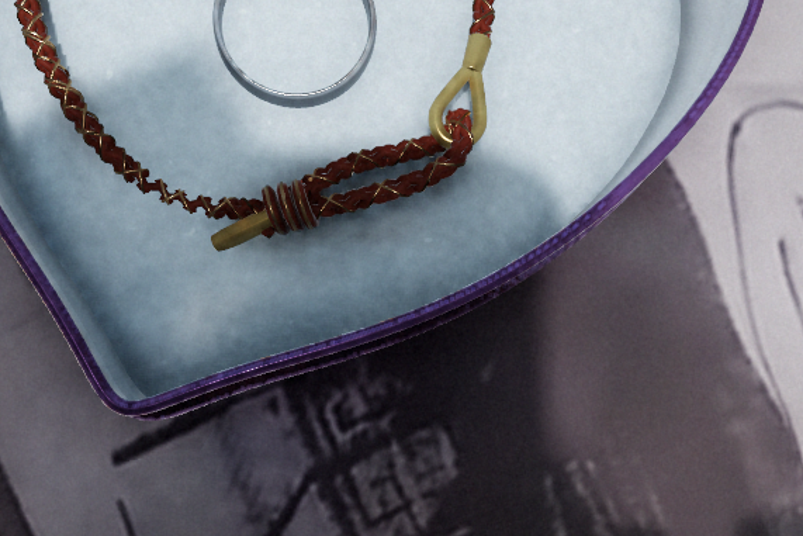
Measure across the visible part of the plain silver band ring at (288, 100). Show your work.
True span ≈ 2.1 cm
Edges: (216, 46), (373, 4)
Span in the image = sqrt((373 - 216)^2 + (46 - 4)^2) = 163 px
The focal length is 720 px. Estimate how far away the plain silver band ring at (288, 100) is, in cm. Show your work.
Distance = focal length * true span / span in the image = 720 * 2.1 / 163 = 9.3 cm
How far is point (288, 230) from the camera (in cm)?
9.5
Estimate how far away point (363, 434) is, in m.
0.114
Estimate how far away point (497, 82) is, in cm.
9.9
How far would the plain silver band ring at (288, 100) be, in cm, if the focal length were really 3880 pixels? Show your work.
Distance = focal length * true span / span in the image = 3880 * 2.1 / 163 = 50.0 cm
